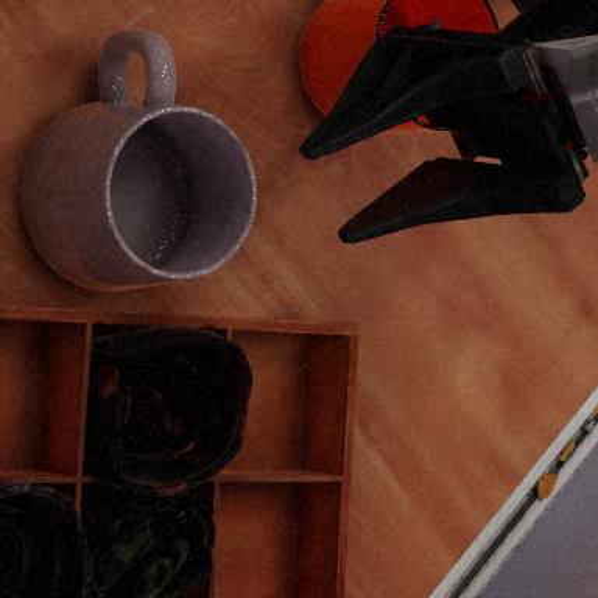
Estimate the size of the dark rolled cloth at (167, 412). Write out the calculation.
Actual size ~ 8.8 cm
Edges: (162, 496), (173, 327)
Size in the image = sqrt((173 - 162)**2 + (496 - 327)**2) = 169 px
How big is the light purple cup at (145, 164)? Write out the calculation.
Actual size ~ 12.0 cm
Edges: (36, 247), (213, 115)
Size in the image = sqrt((213 - 36)**2 + (247 - 115)**2) = 221 px
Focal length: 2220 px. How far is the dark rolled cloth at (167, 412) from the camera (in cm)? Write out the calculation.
Depth = focal length * actual size / size in the image = 2220 * 8.8 / 169 = 115.6 cm
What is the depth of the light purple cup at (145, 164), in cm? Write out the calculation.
Depth = focal length * actual size / size in the image = 2220 * 12.0 / 221 = 120.5 cm
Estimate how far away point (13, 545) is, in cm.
113.8
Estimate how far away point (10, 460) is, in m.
1.176
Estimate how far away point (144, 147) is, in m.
1.218
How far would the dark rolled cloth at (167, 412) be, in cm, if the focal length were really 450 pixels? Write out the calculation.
Depth = focal length * actual size / size in the image = 450 * 8.8 / 169 = 23.4 cm
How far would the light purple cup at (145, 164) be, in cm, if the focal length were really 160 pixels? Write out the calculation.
Depth = focal length * actual size / size in the image = 160 * 12.0 / 221 = 8.7 cm
